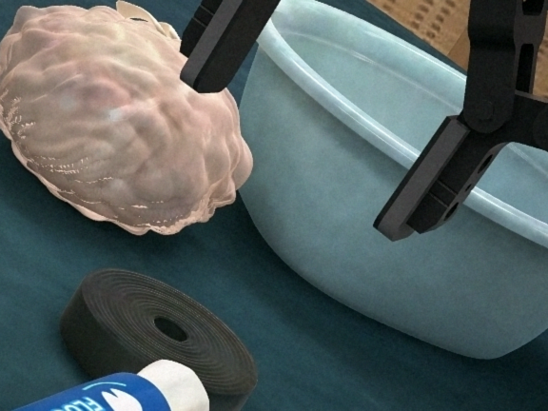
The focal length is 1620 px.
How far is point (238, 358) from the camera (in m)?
0.64
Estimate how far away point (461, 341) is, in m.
0.83
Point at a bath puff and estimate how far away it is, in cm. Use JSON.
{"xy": [123, 104], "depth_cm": 70.5}
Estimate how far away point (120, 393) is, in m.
0.52
